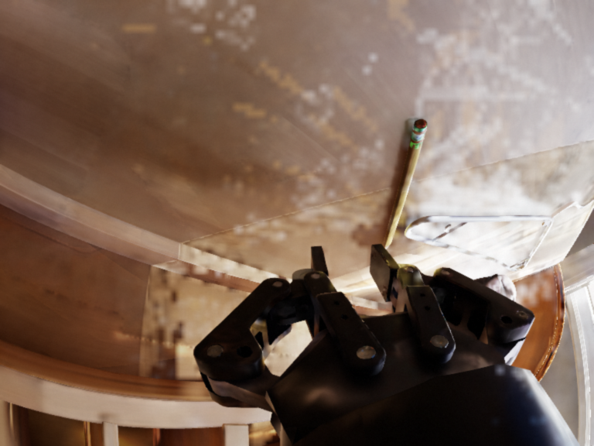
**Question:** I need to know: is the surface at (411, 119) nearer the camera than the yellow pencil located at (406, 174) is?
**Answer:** yes

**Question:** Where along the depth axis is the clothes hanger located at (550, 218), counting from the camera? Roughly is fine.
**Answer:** 24 cm

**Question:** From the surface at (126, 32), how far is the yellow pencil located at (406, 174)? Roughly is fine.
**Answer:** 19 cm

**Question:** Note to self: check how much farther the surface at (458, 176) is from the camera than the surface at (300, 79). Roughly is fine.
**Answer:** 7 cm

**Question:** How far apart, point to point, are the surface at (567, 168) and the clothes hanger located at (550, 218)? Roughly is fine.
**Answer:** 11 cm

